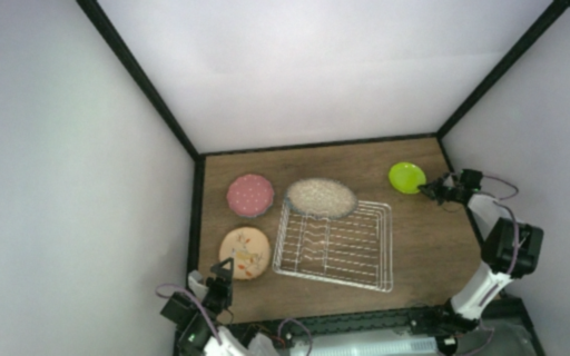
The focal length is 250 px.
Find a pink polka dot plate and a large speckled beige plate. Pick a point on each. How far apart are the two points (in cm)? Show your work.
Pink polka dot plate: pixel (249, 193), depth ~ 107.2 cm
Large speckled beige plate: pixel (310, 194), depth ~ 91.2 cm
Difference in the image plane ~ 24.3 cm
Depth difference = 107.2 - 91.2 = 16.0 cm
Total distance = sqrt(difference in the image plane**2 + depth difference**2) = sqrt(24.3**2 + 16.0**2) = 29.1 cm
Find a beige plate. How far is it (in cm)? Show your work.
Position in the image: (254, 244)
Opposite edges: (244, 226), (244, 279)
Size in the image = 279 - 226 = 53 px
Real size ~ 19.5 cm
Distance = focal length * real size / size in the image = 250 * 19.5 / 53 = 92.0 cm
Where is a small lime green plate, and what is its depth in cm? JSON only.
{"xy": [406, 181], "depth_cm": 109.1}
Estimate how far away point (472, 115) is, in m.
1.037
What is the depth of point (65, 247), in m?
0.479
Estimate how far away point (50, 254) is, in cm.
44.9
